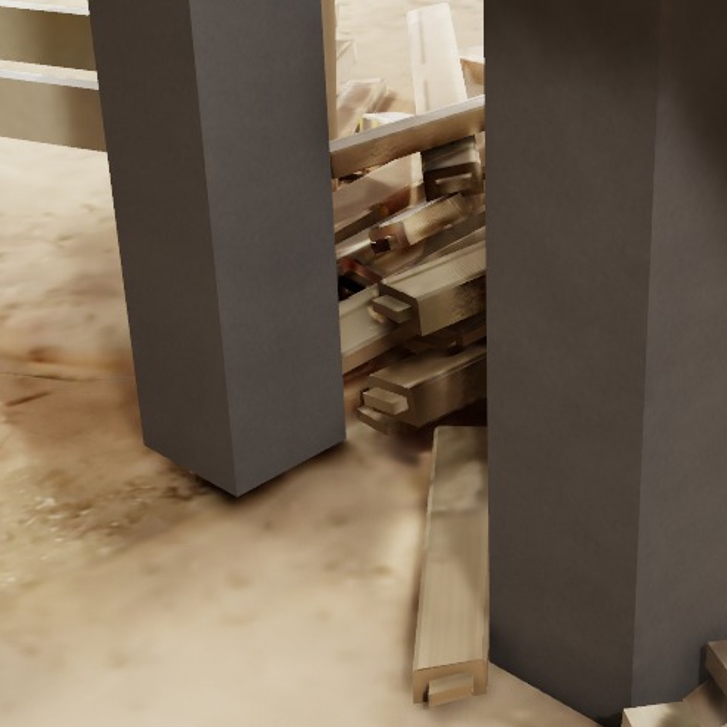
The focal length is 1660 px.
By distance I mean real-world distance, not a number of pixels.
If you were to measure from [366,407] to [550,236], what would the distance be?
1.940 feet

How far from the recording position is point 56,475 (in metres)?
1.618

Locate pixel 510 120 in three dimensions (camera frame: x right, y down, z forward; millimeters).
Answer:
(97, -161, 1104)

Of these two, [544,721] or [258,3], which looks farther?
[258,3]

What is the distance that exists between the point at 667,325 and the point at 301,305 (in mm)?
482

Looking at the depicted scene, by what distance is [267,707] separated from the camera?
129.6cm

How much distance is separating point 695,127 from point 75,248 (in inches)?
47.23

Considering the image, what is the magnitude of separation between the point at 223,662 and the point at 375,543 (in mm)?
211

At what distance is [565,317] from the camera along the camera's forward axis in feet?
3.722

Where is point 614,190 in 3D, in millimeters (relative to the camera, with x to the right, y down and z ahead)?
(159, -110, 1062)

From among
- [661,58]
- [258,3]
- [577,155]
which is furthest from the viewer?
[258,3]

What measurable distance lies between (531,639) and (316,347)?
1.251ft

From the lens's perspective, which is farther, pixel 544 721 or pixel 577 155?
pixel 544 721

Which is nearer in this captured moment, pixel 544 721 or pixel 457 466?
pixel 544 721

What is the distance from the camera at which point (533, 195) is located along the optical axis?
1115 millimetres

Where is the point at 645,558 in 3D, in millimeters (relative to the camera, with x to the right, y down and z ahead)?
(199, 138, 1177)

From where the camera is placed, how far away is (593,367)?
1.132 m

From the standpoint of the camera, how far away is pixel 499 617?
1.308m

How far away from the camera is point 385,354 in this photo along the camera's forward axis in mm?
1766

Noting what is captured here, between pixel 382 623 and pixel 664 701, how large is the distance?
24.9 centimetres

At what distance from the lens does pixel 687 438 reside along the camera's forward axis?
3.826 feet

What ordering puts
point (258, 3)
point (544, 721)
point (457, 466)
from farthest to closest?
point (457, 466)
point (258, 3)
point (544, 721)

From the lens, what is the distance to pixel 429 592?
1.369m
